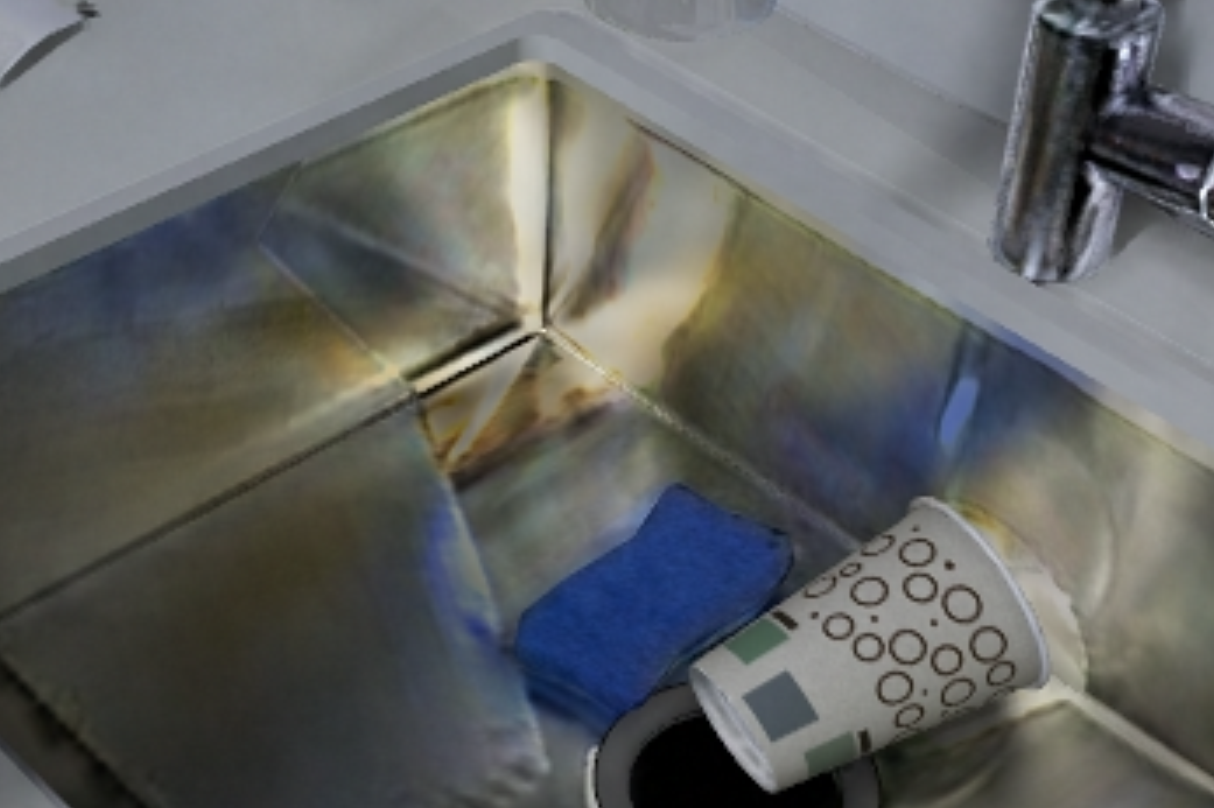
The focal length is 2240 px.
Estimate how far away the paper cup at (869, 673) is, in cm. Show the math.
Physical span ≈ 13.7 cm
Opposite edges: (742, 768), (1008, 570)
Span in pixels = √((1008 - 742)² + (768 - 570)²) = 332 px
Depth = focal length × physical span / span in pixels = 2240 × 13.7 / 332 = 92.4 cm
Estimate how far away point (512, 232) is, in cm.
109.7
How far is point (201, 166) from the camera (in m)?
0.912
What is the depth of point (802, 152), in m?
0.937
